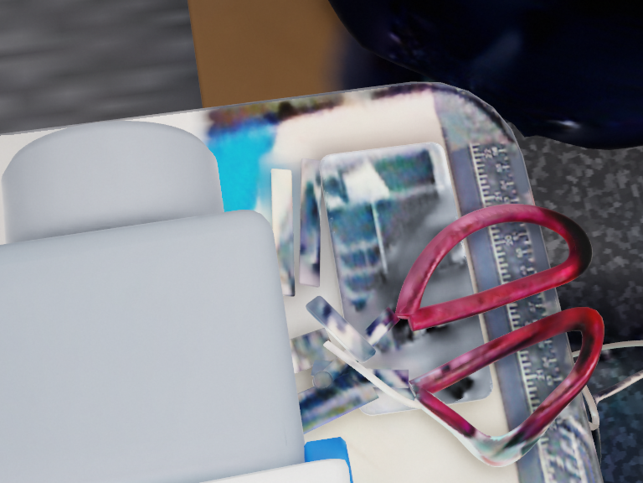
### Which is more close to camera, the small narrow strip seen at (311, 176) or point (160, 136)?
Point (160, 136) sits closer.

### Checking: how far is point (130, 323) from my camera right now? Round it.
Looks like 0.30 m.

### Tell me: the red handled shears seen at (549, 325) or point (156, 215), which is nearer the camera?
That would be point (156, 215).

### I want to know how far the small narrow strip seen at (311, 176) is from the red handled shears seen at (549, 325). Round it.
Around 0.15 m, point to point.

### Order point (280, 309) and point (556, 63) by distance to the camera: which is closest?
Point (280, 309) is in front.

### Is the camera closer to point (440, 236) than to point (553, 119)?
Yep.

